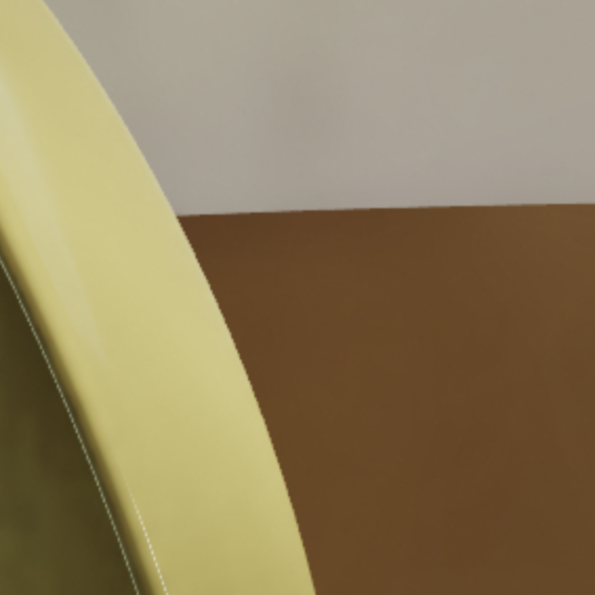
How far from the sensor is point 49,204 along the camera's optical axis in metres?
0.064

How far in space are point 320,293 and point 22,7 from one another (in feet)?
1.498

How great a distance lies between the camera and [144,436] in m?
0.064

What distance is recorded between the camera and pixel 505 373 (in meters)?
0.494

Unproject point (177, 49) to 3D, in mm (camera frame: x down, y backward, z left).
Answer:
(-106, -492, 51)

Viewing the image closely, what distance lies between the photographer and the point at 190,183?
55.5 centimetres

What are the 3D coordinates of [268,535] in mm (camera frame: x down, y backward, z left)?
(15, -74, 2)

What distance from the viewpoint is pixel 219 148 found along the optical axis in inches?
21.10

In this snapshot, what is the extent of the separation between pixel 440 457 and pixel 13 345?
1.267 feet

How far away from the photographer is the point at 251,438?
7.5 cm

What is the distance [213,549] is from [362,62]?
0.442 metres

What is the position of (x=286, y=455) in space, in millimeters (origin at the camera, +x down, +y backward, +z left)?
(65, -479, 4)

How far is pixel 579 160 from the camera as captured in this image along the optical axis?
0.530 m

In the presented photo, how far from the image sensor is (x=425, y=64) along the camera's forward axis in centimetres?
49.1

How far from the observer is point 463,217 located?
0.552 m
